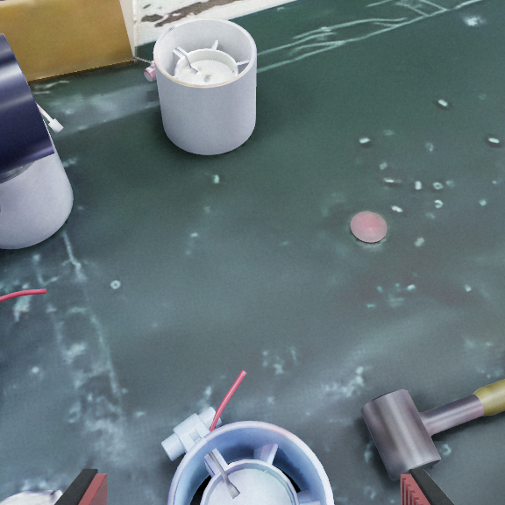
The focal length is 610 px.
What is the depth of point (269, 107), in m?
0.380
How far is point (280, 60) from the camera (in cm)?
40.4
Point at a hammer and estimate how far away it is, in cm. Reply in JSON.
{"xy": [410, 444], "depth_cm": 24.5}
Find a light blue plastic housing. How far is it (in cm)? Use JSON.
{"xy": [256, 444], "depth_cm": 23.3}
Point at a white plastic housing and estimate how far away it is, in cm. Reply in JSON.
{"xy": [196, 63], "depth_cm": 35.3}
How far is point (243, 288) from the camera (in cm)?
30.9
